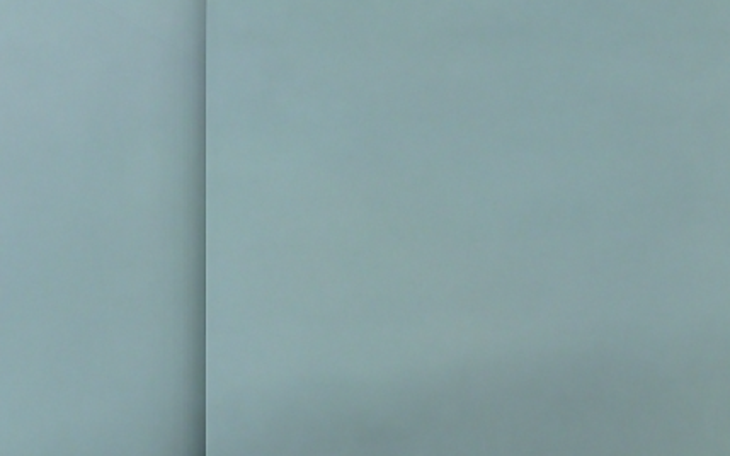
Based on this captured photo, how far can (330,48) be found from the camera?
0.19 meters

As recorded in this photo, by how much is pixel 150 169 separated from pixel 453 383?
3.46 inches

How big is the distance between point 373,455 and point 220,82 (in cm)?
9.7

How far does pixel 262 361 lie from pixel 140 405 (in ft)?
0.09

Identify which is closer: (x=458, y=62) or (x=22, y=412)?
(x=22, y=412)

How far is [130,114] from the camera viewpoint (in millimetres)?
179

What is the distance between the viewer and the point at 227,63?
181 mm

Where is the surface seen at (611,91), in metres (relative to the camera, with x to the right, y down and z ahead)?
(0.063, -0.035, 0.185)

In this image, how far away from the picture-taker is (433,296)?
15.9 centimetres

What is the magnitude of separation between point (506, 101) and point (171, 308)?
0.317 feet

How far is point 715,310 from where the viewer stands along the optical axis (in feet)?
0.53

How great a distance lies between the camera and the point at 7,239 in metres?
0.16

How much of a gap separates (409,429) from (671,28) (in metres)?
0.13

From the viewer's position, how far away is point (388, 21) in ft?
0.63

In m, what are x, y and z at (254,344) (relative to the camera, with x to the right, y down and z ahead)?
(-0.023, 0.025, 0.151)

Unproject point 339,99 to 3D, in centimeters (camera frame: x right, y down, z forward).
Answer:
(-0.6, -3.2, 18.0)

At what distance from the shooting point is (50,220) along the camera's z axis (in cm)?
16.6

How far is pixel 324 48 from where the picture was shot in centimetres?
18.6

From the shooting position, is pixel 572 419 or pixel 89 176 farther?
pixel 89 176

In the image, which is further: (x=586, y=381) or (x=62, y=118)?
(x=62, y=118)

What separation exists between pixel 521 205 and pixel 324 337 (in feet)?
0.19
